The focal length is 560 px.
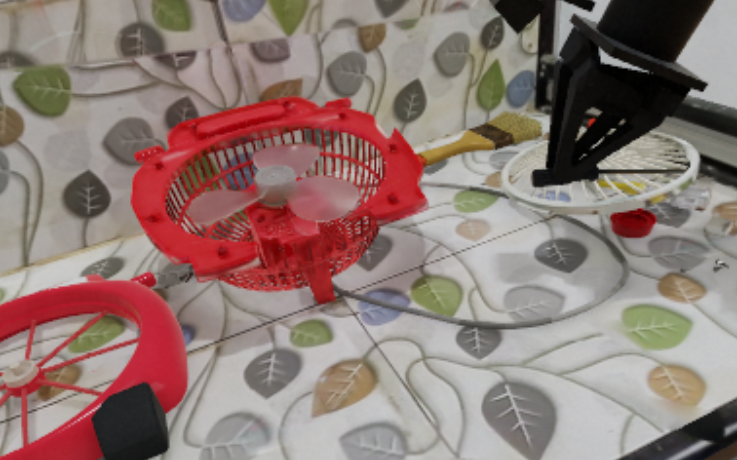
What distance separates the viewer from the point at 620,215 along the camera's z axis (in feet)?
1.748

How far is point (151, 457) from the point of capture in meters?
0.365

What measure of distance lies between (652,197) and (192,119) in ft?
1.557

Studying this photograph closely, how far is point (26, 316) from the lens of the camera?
50.5 centimetres

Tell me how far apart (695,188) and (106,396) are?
53.4cm

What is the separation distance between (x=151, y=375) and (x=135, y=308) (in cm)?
9.0

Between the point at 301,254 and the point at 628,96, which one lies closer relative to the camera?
the point at 628,96

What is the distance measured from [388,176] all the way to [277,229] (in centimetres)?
11.3

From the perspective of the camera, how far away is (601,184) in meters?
0.594

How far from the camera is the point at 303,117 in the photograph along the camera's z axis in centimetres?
60.6

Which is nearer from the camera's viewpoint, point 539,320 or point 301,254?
point 539,320

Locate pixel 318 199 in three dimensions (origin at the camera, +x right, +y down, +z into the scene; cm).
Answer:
(-4.5, -2.4, 50.0)

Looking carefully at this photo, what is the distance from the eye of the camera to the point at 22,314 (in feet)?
1.659

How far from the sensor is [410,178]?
485 millimetres

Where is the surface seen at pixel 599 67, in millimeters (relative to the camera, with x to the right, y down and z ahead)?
(150, -104, 382)

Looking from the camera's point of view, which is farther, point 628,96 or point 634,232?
point 634,232

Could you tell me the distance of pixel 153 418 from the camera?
0.367m
